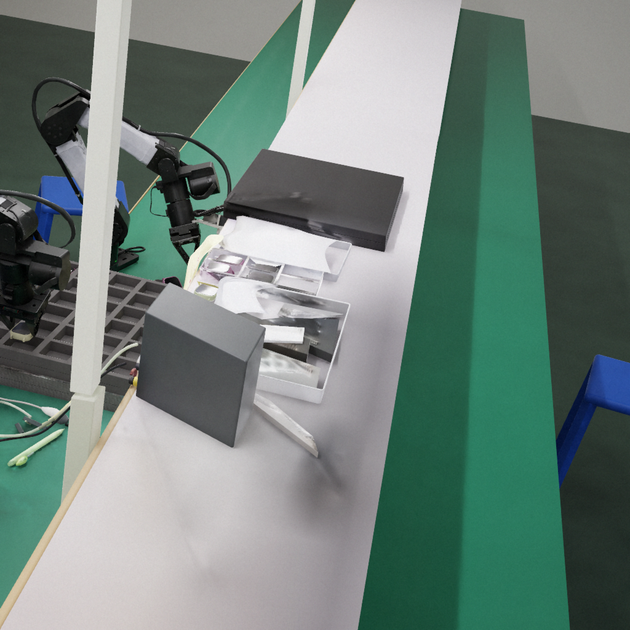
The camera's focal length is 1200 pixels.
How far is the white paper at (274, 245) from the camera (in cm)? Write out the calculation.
Actual span ≈ 20.7 cm
Endpoints: (227, 234), (325, 257)
Span in the image = √((325 - 227)² + (257 - 234)²) = 101 px
Depth = focal length · actual span / span in the image = 1200 · 20.7 / 101 = 245.9 cm
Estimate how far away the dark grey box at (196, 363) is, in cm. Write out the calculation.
Actual span ≈ 19.0 cm
Endpoints: (142, 337), (255, 391)
Span in the image = √((255 - 142)² + (391 - 337)²) = 125 px
Depth = focal length · actual span / span in the image = 1200 · 19.0 / 125 = 182.4 cm
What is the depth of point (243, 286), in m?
2.18
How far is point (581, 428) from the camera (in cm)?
329.9
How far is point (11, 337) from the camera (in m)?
2.28
